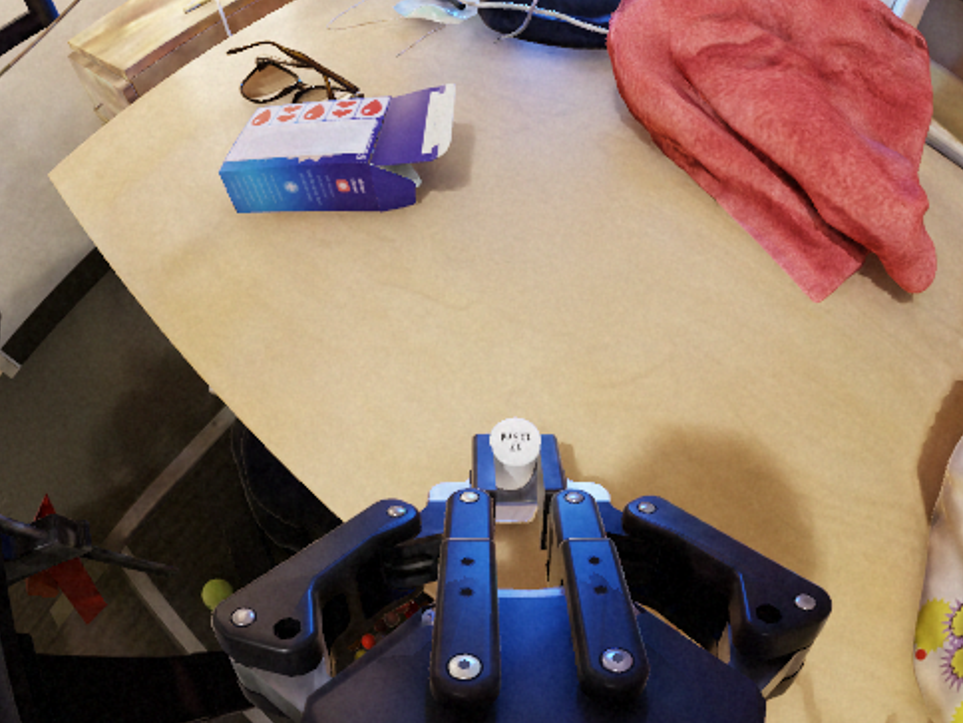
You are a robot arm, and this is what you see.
1. Test item: indicate whether the sunglasses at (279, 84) is located left or right of the gripper.
left
2. Where does the red towel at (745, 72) sit, left or right, with respect to the gripper?
right
3. Ignoring left-right and up-down, how far ahead of the fingers along the gripper's pointing direction is the red towel (cm)? Number only.
15.1
